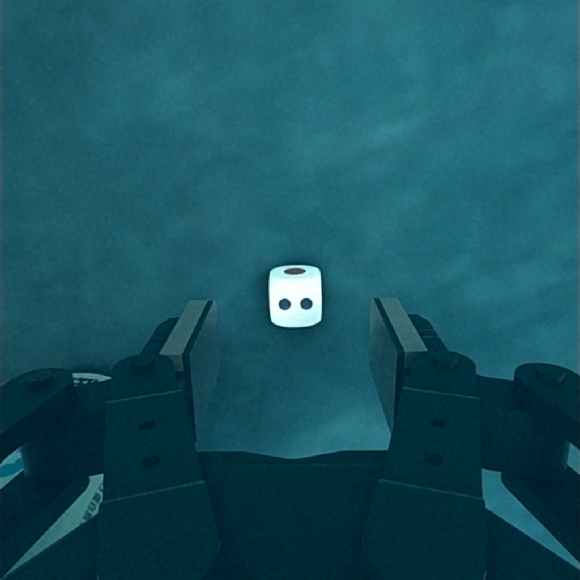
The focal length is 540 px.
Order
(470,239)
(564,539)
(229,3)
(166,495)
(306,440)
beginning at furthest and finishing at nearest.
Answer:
(306,440), (470,239), (229,3), (564,539), (166,495)

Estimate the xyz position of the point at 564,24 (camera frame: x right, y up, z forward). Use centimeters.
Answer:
(8.5, 8.2, 16.6)

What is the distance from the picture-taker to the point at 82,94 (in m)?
0.173

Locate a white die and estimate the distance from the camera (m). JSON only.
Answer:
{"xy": [291, 299], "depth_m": 0.177}

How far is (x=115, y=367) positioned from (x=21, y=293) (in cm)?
10.9

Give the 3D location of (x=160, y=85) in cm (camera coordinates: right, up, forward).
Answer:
(-4.2, 6.6, 17.2)

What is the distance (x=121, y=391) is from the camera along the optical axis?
9.9 centimetres

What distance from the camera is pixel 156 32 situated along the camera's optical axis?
0.549 ft

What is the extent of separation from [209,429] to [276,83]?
0.131m

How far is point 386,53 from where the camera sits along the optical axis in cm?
16.9

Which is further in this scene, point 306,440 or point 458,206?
point 306,440

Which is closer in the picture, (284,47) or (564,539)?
(564,539)

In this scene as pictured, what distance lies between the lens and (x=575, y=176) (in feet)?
0.593

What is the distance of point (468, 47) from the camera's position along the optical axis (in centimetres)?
16.8

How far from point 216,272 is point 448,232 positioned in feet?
0.272

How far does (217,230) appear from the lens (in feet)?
0.616

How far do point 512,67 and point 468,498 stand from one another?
152mm

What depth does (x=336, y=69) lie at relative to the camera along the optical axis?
0.170 meters
